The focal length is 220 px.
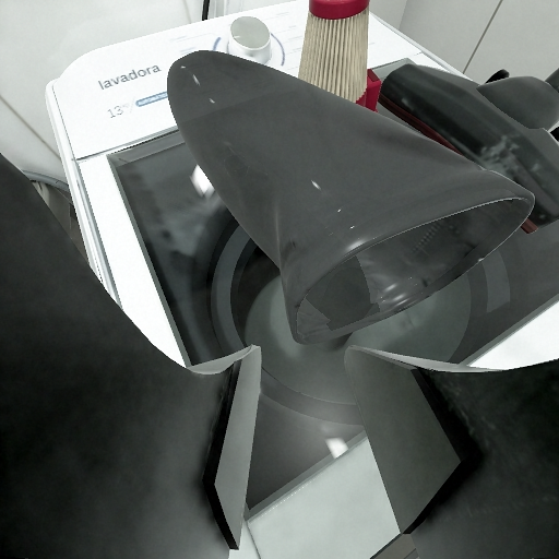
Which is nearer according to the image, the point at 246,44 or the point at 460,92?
the point at 460,92

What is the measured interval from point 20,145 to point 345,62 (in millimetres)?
536

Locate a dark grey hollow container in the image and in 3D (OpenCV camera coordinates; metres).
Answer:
(440, 205), at (0.056, -0.026, 0.075)

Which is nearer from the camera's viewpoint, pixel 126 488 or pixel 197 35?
pixel 126 488

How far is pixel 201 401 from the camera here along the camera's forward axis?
0.040m

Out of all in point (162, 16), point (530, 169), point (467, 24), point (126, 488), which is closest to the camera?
point (126, 488)

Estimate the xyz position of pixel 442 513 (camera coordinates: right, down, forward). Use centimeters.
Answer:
(3.9, 5.6, 5.2)

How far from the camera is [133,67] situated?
284 mm

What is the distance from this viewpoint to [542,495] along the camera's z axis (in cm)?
3.2

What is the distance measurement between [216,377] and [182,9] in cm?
55.5

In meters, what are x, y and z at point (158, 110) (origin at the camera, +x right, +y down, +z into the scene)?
(-0.155, -0.216, 0.279)

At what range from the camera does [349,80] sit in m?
0.213

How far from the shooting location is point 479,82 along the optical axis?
43.3cm

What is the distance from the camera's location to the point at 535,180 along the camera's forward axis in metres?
0.206

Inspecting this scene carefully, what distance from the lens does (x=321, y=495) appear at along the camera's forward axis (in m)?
0.142

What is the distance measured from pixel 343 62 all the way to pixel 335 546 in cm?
37.0

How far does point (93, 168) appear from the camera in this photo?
246mm

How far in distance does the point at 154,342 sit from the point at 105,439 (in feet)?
0.605
